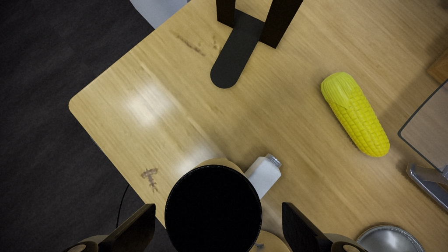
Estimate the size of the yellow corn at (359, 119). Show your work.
Physical span ≈ 14.2 cm
Edges: (330, 74), (382, 156)
Span in the image = √((382 - 330)² + (156 - 74)²) = 97 px
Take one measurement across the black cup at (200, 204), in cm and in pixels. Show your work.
Physical span ≈ 7.5 cm
Edges: (165, 204), (261, 204)
Span in the image = 261 - 165 = 96 px
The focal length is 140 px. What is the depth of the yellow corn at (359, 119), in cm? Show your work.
Depth = focal length × physical span / span in the image = 140 × 14.2 / 97 = 20.5 cm
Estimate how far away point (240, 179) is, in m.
0.17
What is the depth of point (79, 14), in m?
1.16
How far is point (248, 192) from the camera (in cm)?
14.9
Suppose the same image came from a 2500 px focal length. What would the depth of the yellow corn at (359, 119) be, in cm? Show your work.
Depth = focal length × physical span / span in the image = 2500 × 14.2 / 97 = 366.0 cm
